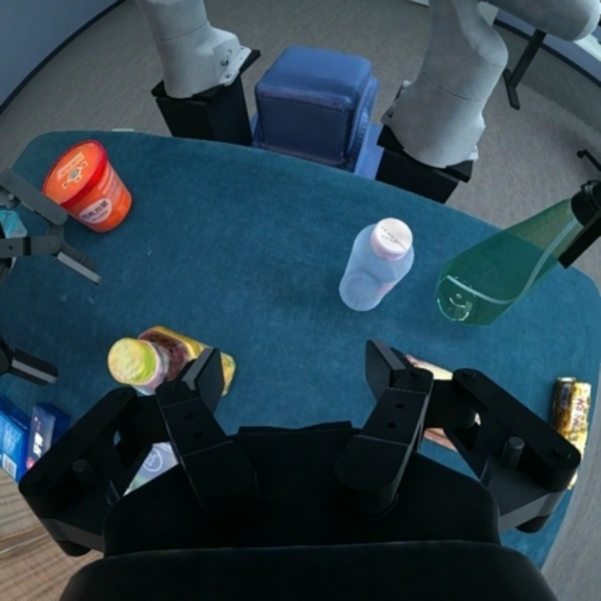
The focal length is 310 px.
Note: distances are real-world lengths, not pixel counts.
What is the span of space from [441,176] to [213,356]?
1.596 feet

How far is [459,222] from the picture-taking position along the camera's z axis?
427mm

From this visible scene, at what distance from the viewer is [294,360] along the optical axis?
1.235 feet

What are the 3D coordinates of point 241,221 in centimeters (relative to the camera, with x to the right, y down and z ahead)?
(-8.5, -11.4, 42.9)

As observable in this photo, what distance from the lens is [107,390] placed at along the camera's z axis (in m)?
0.36

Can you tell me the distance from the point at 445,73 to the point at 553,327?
0.41 metres

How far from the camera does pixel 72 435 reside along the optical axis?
6.6 cm

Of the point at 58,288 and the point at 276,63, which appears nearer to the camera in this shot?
the point at 58,288

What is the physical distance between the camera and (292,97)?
48.7cm

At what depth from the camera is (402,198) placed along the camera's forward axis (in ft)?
1.44

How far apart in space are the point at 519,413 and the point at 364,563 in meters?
0.08

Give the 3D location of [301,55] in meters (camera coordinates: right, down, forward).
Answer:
(0.003, -0.516, 0.508)

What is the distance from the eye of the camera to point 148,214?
0.44 m

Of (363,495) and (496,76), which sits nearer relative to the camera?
(363,495)

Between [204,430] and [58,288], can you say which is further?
[58,288]

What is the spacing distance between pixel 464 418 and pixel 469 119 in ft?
1.46

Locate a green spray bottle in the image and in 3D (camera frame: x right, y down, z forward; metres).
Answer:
(480, 281), at (0.181, -0.019, 0.274)

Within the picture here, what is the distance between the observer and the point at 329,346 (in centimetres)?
38.0
